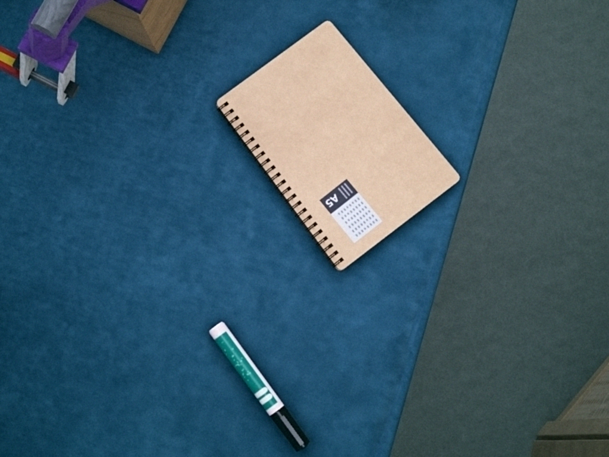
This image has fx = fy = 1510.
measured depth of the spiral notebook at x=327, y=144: 5.0 feet.
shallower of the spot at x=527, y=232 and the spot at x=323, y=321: The spot at x=323, y=321.
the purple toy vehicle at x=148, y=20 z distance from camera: 4.7 feet.
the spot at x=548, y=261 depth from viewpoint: 7.7 feet.
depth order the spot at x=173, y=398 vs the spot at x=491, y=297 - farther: The spot at x=491, y=297.
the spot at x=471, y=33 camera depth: 5.1 feet.
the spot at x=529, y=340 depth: 7.6 feet.
